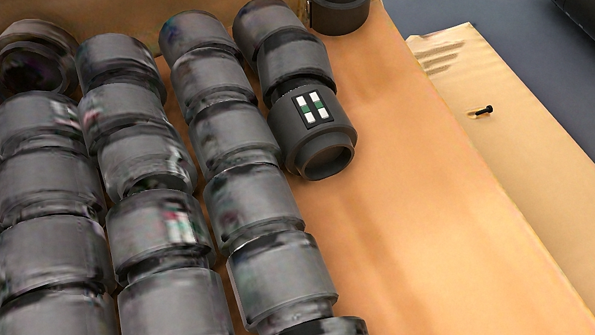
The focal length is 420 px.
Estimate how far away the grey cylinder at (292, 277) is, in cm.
11.4
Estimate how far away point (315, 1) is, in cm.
17.1
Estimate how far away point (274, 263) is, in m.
0.109
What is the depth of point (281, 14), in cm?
15.7
